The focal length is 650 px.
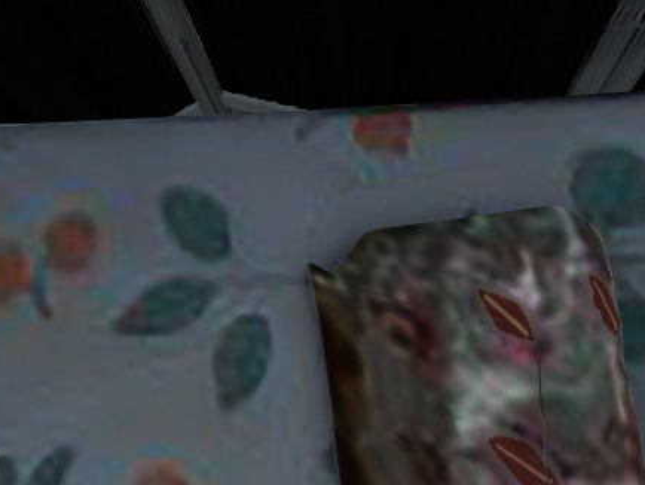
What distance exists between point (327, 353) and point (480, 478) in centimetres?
6.4

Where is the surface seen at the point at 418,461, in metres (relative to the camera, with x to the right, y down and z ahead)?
(0.027, 0.061, 0.176)

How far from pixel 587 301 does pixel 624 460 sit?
1.73 inches

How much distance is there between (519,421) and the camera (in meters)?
0.174

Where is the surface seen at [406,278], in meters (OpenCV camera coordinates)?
(0.025, 0.011, 0.195)

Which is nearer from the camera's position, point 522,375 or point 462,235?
point 522,375

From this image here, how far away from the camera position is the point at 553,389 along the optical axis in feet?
0.579

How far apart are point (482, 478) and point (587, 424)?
32 mm

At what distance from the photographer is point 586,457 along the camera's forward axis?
0.169m

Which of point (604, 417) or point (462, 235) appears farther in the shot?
point (462, 235)

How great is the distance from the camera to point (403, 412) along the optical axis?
183 mm

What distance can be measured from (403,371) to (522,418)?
0.115 ft

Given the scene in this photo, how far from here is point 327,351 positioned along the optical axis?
21.0 cm

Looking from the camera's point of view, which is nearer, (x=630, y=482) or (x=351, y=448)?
(x=630, y=482)

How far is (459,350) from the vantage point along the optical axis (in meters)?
0.182

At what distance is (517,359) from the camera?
180 mm

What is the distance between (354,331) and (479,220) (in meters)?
0.051

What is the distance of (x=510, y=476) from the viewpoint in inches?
6.54

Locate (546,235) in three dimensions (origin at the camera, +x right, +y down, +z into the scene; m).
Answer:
(0.065, -0.002, 0.192)

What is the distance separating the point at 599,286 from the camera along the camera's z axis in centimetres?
18.8

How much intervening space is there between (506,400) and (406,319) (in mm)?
36
